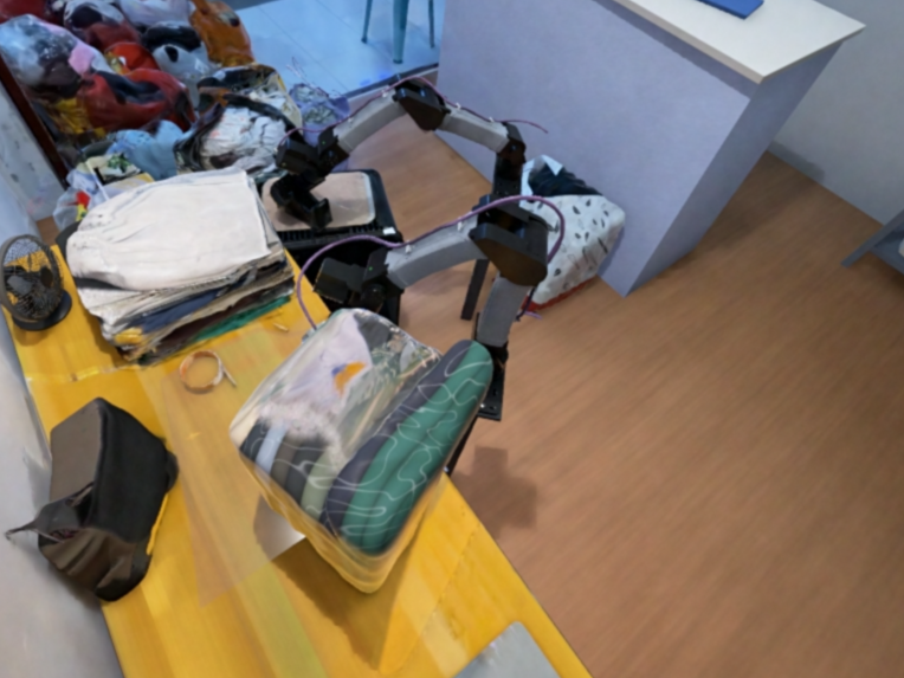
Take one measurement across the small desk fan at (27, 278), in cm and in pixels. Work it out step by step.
Real size ≈ 20.4 cm
Edges: (13, 235), (45, 330)
Size in pixels = √((45 - 13)² + (330 - 235)²) = 100 px
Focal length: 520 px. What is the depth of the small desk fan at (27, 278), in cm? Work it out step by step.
Depth = focal length · real size / size in pixels = 520 · 20.4 / 100 = 106.1 cm
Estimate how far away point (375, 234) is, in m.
1.476
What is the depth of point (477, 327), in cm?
96.1
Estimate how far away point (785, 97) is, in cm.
161.4
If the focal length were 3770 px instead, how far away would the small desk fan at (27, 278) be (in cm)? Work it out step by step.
Depth = focal length · real size / size in pixels = 3770 · 20.4 / 100 = 769.1 cm
